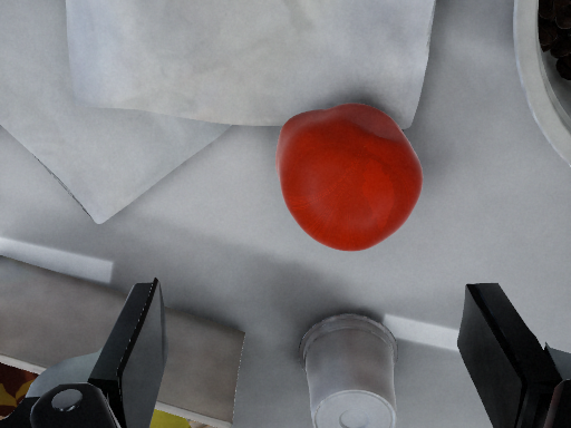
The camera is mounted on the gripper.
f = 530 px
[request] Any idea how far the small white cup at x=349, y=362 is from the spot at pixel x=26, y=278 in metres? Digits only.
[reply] 0.154
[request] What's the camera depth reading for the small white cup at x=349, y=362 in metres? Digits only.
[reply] 0.240
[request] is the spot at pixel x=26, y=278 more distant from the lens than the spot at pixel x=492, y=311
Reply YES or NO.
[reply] YES
